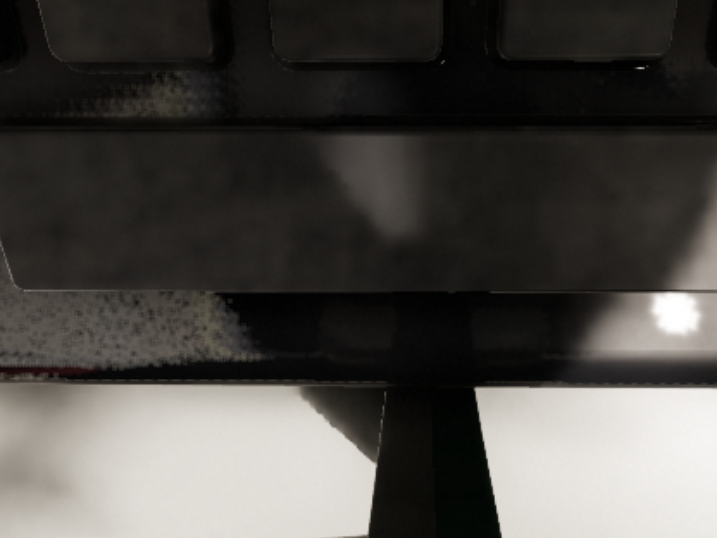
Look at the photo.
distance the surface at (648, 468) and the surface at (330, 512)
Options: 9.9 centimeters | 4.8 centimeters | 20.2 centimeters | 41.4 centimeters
4.8 centimeters
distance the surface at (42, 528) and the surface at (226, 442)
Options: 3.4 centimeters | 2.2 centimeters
3.4 centimeters
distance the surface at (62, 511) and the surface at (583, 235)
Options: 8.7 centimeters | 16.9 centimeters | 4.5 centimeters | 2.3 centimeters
8.7 centimeters
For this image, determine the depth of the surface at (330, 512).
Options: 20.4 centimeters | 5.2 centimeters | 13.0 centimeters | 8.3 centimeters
8.3 centimeters
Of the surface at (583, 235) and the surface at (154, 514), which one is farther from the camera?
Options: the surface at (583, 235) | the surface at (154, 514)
the surface at (154, 514)
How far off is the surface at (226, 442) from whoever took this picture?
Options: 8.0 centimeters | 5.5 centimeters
8.0 centimeters
